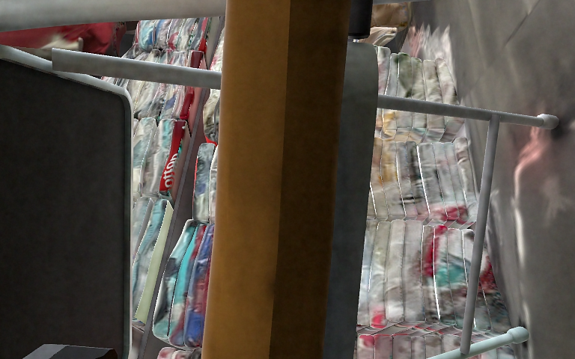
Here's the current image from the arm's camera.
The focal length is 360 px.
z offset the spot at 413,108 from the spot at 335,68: 45 centimeters
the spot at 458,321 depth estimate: 78 centimeters
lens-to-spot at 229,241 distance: 6 centimeters
